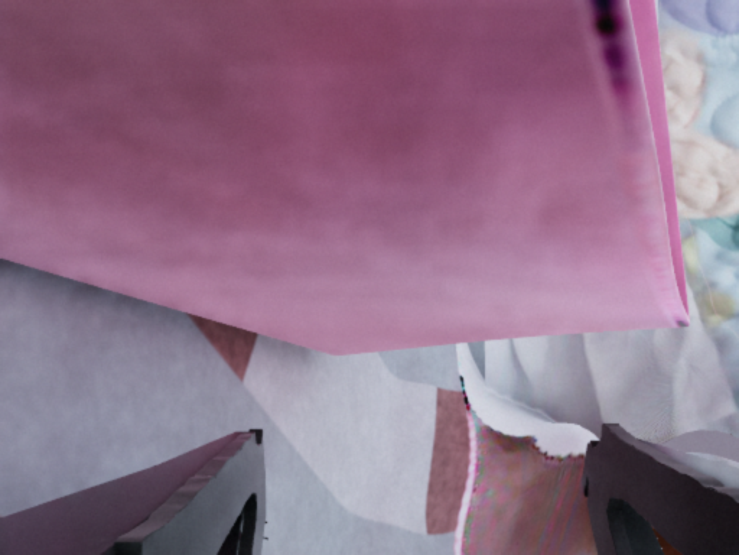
foreground pick, the surface at (254,503) vs the surface at (448,10): the surface at (448,10)
foreground pick, the surface at (328,275) vs the surface at (231,58): the surface at (231,58)
foreground pick, the surface at (533,55) vs the surface at (614,216): the surface at (533,55)
the surface at (565,72) z-depth: 7.7 cm
est. distance the surface at (231,58) to the surface at (614,216): 6.7 cm
